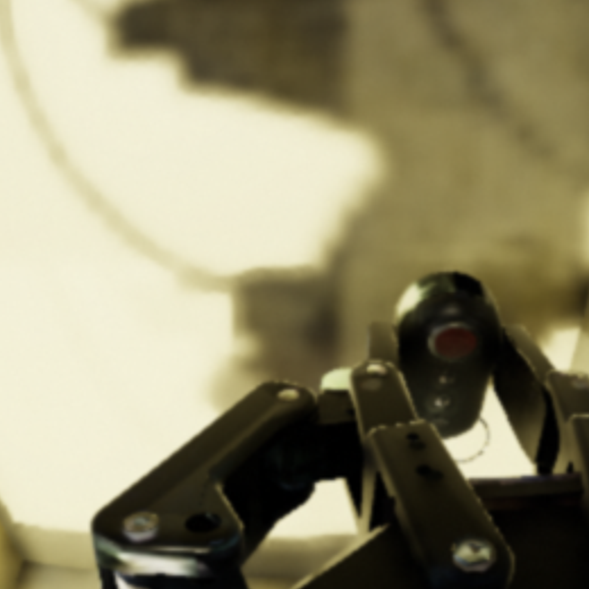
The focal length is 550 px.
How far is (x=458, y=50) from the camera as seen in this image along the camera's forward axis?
150 mm

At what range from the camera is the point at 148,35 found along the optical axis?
145 mm

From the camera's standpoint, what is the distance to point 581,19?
0.471 feet

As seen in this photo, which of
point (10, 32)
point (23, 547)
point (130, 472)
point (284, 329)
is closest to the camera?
point (10, 32)

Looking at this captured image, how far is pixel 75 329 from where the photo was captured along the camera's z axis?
19.4 centimetres

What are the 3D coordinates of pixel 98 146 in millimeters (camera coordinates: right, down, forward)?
(-62, -45, 161)

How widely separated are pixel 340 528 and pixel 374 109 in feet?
0.648

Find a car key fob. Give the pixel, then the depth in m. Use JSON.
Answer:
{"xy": [467, 343], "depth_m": 0.147}

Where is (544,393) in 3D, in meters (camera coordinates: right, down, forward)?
(0.059, 0.025, 0.121)

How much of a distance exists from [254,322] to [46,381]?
91 mm

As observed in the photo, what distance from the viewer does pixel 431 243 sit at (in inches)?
7.13

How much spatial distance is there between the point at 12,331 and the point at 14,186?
0.194 feet

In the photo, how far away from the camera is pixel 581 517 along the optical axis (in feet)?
0.251

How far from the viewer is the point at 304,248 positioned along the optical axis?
0.180 metres

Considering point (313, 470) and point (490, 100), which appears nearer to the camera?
point (313, 470)

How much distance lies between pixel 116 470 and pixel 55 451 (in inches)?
1.13

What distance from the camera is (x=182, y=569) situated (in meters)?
0.074

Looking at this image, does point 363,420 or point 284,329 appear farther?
point 284,329
